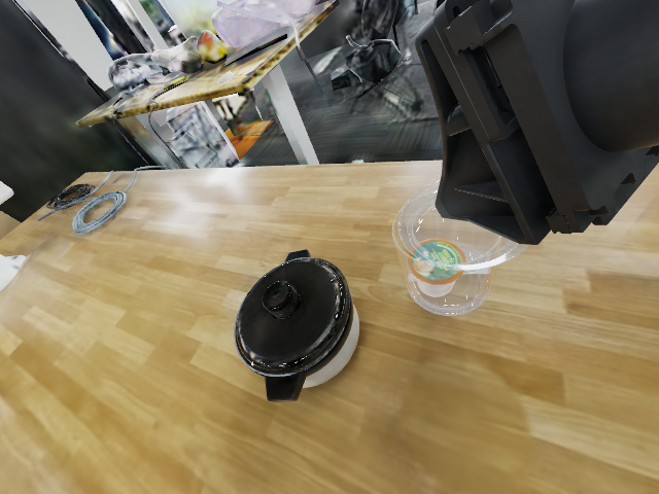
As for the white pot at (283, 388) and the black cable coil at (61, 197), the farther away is the black cable coil.
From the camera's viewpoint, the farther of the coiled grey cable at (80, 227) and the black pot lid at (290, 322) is the coiled grey cable.
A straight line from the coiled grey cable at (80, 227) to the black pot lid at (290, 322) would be 75.3 cm long.
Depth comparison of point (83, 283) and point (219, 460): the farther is point (83, 283).
